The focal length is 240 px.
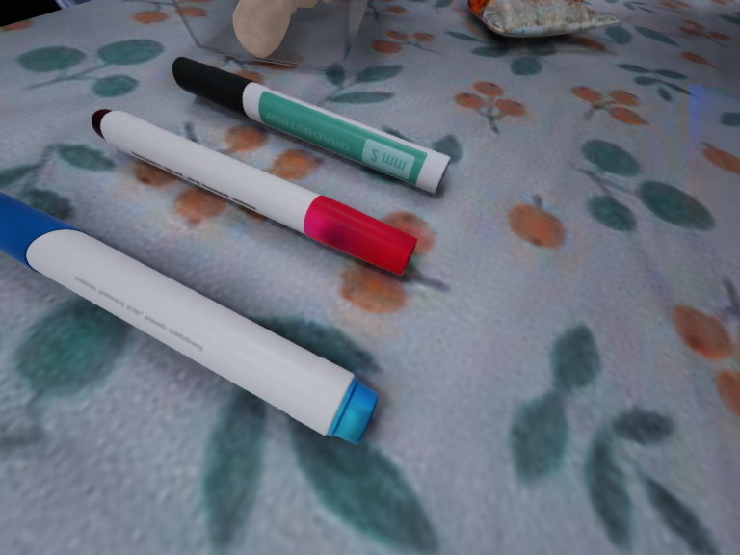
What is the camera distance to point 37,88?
128 mm

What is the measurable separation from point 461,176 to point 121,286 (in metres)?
0.137

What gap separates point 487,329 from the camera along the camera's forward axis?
8.6 centimetres

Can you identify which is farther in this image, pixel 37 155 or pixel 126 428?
pixel 37 155

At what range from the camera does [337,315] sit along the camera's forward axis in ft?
0.276

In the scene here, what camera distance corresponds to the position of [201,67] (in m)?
0.117

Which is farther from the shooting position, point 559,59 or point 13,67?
point 559,59

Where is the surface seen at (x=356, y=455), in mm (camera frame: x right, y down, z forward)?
(-4, 49, 67)

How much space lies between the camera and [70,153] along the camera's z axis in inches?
4.28

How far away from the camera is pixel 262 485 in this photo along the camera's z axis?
6.2 centimetres

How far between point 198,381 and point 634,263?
0.172 metres

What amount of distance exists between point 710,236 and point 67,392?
0.257m

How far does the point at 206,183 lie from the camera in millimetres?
94

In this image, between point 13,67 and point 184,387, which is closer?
point 184,387

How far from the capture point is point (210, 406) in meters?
0.069

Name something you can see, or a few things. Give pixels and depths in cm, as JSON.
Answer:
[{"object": "red capped pen", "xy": [131, 139], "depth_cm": 9.6}, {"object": "blue capped pen", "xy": [117, 289], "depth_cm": 6.6}, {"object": "black capped marker", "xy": [384, 147], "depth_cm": 10.5}]

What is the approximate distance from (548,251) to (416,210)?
59 millimetres

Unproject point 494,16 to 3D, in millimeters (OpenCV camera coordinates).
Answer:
(95, -199, 185)
